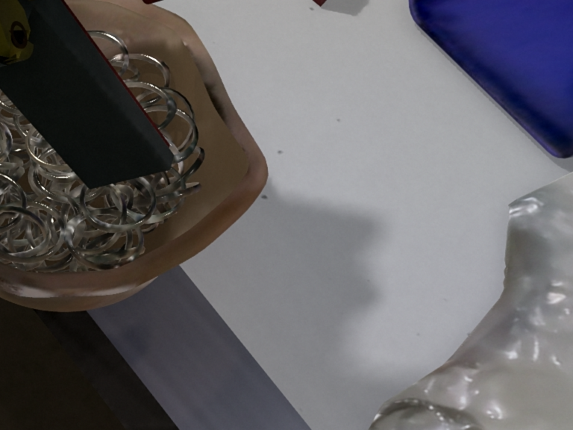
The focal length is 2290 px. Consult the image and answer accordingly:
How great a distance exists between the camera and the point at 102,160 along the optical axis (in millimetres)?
538

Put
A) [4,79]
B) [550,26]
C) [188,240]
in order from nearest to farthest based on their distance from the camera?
[4,79] → [188,240] → [550,26]

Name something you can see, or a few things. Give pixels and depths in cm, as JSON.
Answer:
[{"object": "metal hoop", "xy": [71, 228], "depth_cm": 61.6}]

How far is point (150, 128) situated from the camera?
0.532 meters

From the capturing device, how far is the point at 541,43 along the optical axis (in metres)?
0.694

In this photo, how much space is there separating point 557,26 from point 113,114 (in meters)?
0.207

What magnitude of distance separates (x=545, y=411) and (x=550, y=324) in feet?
0.099

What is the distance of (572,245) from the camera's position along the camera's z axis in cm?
66.6

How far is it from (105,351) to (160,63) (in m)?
0.084

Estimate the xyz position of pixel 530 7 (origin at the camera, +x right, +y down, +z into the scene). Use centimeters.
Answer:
(7.4, -6.3, 69.5)

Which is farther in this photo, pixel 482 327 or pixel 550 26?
pixel 550 26

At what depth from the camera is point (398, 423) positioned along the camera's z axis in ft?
2.044

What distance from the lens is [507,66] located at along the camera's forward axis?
705 millimetres

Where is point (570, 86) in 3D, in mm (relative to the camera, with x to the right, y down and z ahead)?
(85, -39, 689)

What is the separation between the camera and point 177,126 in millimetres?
659

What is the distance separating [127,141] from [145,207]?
4.57 inches

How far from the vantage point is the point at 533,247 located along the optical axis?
26.18 inches

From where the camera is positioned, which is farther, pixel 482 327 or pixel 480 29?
pixel 480 29
